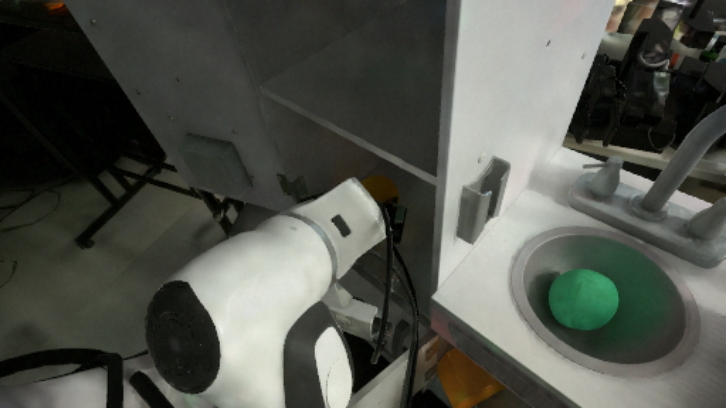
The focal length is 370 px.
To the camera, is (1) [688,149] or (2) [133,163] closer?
(1) [688,149]

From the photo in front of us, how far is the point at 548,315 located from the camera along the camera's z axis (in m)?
0.428

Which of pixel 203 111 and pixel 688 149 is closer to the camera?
pixel 688 149

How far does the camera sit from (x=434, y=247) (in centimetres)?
34.7

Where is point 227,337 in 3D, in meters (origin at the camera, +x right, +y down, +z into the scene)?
(-0.082, 0.081, 0.225)

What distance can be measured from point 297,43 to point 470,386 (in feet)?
1.537

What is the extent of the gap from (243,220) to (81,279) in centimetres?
133.7

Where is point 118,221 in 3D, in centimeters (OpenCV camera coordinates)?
(-112.4, 8.1, 171.8)

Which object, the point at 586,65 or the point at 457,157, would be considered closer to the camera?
the point at 457,157

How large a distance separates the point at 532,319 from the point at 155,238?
65.42 inches

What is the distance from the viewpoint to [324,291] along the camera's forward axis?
33.2 centimetres

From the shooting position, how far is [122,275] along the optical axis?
1.521m

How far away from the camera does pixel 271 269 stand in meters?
0.266

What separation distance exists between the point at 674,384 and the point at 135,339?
1520 mm

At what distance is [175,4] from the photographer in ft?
1.247

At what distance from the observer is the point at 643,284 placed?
0.403 meters

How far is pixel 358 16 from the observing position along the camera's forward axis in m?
0.465

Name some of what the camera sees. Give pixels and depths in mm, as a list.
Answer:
- tap spout (669, 180): 371 mm
- green ball (577, 292): 384 mm
- tap knob (705, 224): 371 mm
